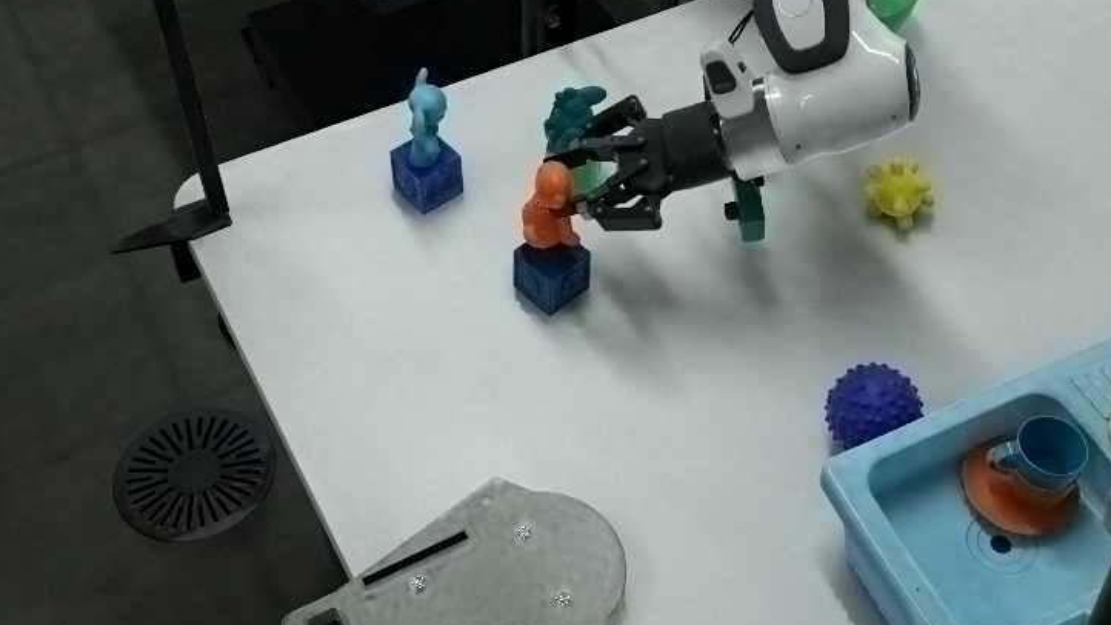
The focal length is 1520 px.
(1) I'd like to know which is nearer the camera: the yellow spiky toy at (904, 193) or the blue cup at (1039, 459).
Solution: the blue cup
(2) Does the blue cup at (1039, 459) stretch wider than 0.11 metres?
Solution: no
